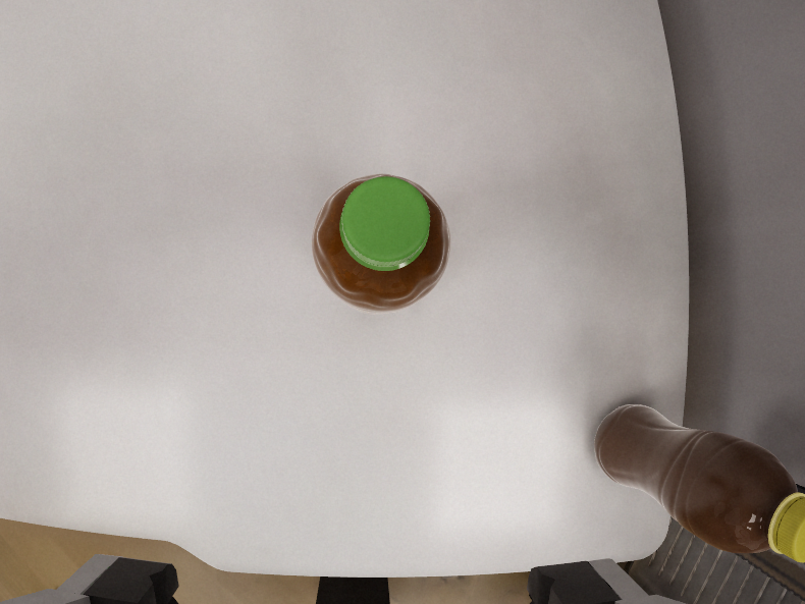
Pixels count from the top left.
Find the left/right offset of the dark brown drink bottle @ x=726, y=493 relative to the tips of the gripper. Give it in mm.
right: 191 millimeters
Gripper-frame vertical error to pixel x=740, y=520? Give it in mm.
down: 49 millimeters
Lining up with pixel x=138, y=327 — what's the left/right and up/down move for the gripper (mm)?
left: 175 millimeters / up: 43 millimeters
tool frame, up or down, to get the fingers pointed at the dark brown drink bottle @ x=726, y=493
down
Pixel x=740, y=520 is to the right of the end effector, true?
yes
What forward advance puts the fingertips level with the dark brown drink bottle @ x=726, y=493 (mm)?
133 millimeters
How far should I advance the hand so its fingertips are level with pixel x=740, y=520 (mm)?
121 millimeters
